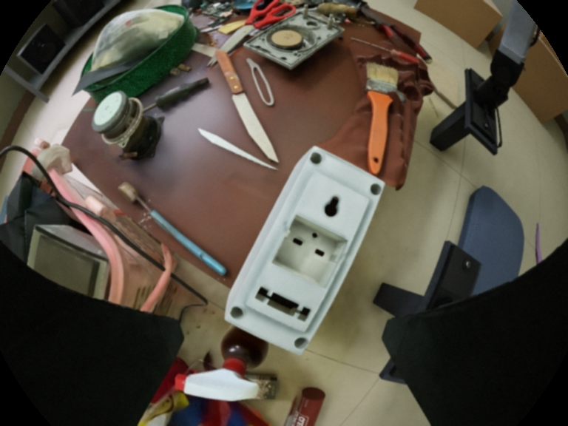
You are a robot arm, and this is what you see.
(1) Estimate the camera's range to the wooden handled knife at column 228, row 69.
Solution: 291 mm
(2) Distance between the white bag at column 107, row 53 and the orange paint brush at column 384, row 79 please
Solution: 510 mm
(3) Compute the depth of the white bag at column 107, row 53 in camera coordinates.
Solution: 234 mm
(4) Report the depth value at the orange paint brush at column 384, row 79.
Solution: 283 mm
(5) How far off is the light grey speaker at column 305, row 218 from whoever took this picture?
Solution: 154 mm
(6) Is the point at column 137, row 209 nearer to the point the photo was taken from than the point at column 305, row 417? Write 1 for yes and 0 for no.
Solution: 1
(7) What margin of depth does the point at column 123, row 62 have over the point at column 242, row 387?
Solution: 82 mm
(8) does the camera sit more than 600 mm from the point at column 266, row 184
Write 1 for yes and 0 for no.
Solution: 0
